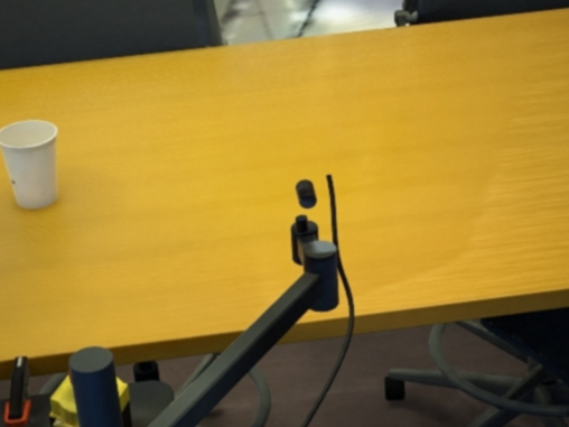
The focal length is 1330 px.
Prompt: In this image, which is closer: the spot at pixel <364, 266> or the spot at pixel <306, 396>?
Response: the spot at pixel <364, 266>

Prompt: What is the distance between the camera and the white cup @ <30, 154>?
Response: 1.89 metres

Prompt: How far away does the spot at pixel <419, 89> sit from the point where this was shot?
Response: 2.24 metres

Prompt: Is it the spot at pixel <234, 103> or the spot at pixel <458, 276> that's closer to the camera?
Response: the spot at pixel <458, 276>

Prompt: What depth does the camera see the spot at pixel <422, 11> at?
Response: 2.57 metres

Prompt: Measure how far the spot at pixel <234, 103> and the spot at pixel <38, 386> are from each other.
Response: 1.29 metres

